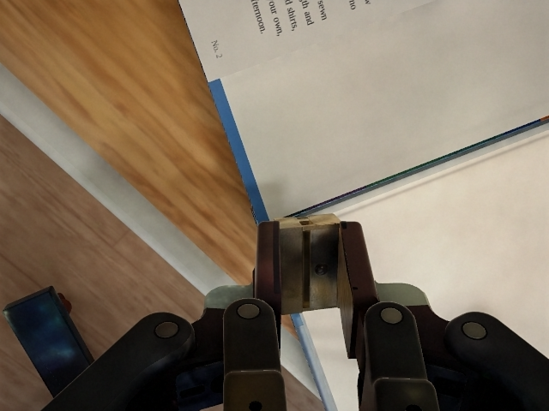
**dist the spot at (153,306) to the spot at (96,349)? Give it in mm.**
Approx. 132 mm

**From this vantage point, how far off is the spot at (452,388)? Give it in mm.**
Approx. 130 mm

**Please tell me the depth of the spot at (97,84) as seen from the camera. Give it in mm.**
Approx. 245 mm

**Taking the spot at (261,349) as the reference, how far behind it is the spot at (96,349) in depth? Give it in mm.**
Approx. 926 mm

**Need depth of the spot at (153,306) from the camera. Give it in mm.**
Approx. 1047 mm

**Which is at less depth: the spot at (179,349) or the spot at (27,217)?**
The spot at (179,349)

